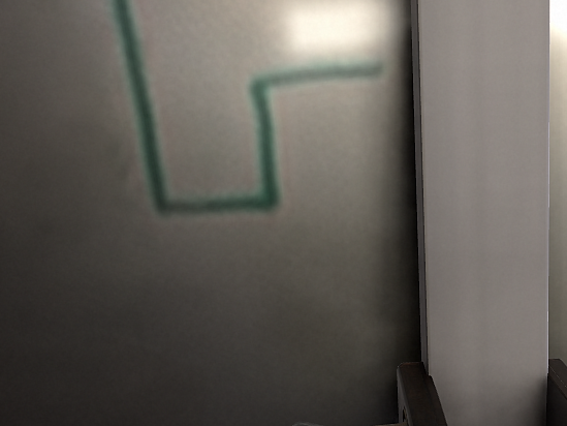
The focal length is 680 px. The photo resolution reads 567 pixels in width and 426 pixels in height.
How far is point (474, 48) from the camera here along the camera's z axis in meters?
0.136

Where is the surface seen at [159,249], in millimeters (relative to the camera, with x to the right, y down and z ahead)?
(-30, 9, 169)

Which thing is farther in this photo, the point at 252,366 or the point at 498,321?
the point at 252,366

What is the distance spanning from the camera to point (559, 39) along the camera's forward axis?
15.0 cm

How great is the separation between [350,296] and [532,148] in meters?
0.056

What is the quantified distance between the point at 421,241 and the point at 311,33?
0.176ft

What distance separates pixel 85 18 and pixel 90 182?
0.038 metres

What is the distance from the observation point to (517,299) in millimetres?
144

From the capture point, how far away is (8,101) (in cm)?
16.6

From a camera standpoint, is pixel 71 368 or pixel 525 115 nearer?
pixel 525 115

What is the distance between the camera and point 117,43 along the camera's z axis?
16.1 centimetres

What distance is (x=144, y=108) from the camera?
16.3cm

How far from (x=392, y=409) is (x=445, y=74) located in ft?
0.276

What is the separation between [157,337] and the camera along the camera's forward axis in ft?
0.566

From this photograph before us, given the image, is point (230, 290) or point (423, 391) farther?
point (230, 290)

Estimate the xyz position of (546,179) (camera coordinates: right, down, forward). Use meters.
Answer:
(0.055, -0.007, 0.140)

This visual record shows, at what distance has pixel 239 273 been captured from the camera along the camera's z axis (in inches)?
6.59

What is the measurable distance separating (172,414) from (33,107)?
8.3 cm

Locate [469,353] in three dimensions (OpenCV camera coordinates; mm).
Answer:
(41, 31, 147)

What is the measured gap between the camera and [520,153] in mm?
139
